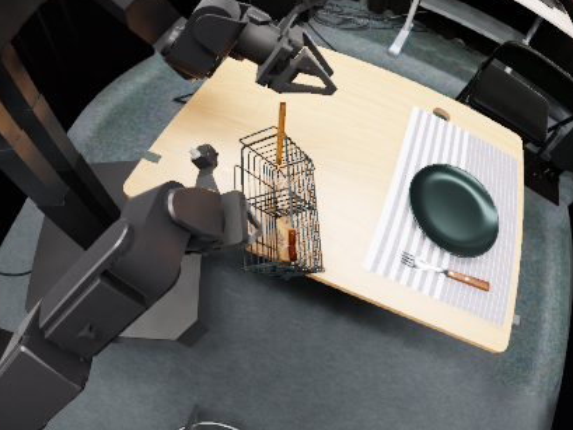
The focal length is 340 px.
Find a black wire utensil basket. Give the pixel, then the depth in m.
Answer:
(317, 269), 0.510 m

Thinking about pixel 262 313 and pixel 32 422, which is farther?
pixel 262 313

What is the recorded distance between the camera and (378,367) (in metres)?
1.081

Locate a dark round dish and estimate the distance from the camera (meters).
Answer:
(472, 224), 0.615 meters

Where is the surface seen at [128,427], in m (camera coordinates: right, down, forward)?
(-0.551, 0.713, 0.919)

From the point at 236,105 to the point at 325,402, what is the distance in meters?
0.947

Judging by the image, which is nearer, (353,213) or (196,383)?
(353,213)

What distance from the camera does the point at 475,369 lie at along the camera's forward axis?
1.086 metres

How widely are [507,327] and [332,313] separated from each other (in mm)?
701

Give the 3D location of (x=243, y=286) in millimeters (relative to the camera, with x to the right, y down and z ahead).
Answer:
(-155, 253, 1189)

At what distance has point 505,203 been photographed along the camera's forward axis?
657 mm

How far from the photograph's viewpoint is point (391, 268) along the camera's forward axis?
568mm

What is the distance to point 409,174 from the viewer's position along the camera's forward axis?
26.23 inches

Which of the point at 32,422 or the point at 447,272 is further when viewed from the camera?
the point at 447,272

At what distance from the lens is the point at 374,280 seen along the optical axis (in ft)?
1.832

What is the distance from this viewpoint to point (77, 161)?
697 mm

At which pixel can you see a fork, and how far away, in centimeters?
[461,278], 55.8 centimeters

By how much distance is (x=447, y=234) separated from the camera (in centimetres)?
60.0

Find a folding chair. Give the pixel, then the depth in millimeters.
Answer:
[534, 114], 1204 millimeters

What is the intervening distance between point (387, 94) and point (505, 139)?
0.338m

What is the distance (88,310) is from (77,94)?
164.8cm
